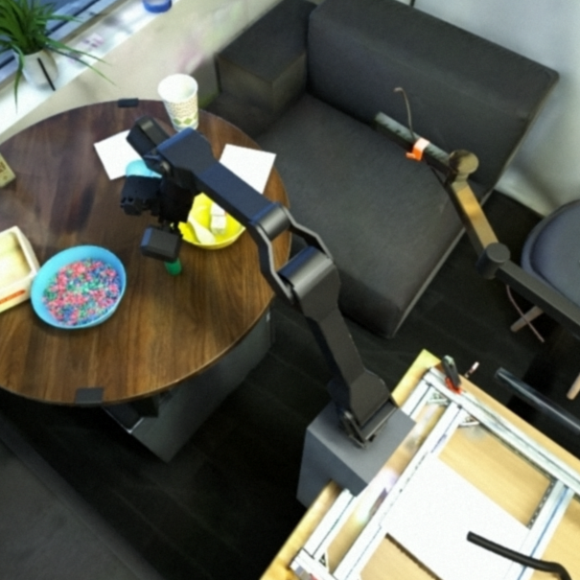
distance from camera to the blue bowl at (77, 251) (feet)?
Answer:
It's about 3.4 ft away.
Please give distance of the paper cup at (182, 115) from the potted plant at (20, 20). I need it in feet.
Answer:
Roughly 2.0 ft.
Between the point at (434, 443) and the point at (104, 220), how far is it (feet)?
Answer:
Approximately 2.8 ft.
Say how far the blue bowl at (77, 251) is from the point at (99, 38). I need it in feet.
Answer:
I get 3.3 ft.
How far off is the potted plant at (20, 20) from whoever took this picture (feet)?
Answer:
Its depth is about 4.6 ft.
